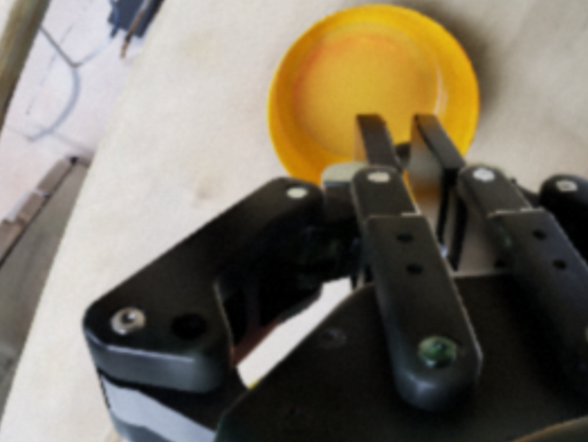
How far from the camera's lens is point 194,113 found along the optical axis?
0.226 meters

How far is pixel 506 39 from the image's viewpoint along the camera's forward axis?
0.216 meters

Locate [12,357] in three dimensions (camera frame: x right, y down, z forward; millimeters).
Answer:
(-354, 178, 682)

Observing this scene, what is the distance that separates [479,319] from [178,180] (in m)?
0.170

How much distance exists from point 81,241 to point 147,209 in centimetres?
3.5

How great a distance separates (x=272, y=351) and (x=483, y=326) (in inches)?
7.95

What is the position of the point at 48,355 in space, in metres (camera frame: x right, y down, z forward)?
(-0.125, 0.070, 0.281)

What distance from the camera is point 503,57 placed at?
220mm

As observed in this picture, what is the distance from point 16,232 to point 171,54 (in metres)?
0.781

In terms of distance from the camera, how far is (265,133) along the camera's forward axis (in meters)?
0.231

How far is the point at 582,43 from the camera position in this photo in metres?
0.218

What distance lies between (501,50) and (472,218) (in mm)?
128

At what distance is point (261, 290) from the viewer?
128 millimetres

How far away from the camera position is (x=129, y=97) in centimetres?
22.2

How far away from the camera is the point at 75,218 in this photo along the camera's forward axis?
24.6cm

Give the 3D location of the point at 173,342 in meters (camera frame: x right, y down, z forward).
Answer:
(-0.017, 0.018, 0.083)

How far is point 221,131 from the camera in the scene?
0.755ft
